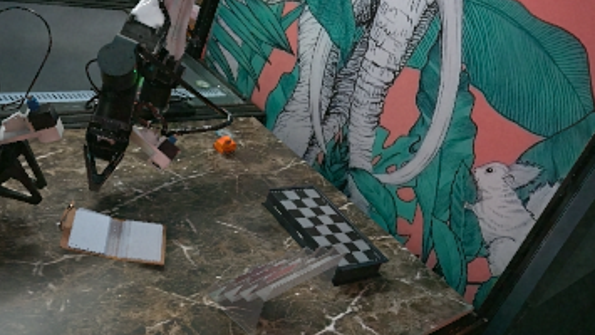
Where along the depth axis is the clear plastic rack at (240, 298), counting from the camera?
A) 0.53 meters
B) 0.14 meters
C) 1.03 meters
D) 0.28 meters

C) 1.03 meters

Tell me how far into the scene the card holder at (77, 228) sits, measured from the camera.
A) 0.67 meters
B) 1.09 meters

B) 1.09 meters

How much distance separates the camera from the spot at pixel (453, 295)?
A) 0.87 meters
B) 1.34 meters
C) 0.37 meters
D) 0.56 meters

B) 1.34 meters

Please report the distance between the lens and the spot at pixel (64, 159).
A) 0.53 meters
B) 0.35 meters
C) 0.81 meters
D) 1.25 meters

D) 1.25 meters

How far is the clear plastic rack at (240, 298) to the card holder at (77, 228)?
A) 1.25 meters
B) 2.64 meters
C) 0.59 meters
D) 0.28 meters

D) 0.28 meters

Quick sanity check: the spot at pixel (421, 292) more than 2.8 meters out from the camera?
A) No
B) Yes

A) No

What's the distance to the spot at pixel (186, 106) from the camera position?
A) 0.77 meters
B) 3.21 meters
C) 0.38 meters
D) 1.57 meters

D) 1.57 meters

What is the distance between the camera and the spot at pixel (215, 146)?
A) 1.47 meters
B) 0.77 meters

A) 1.47 meters

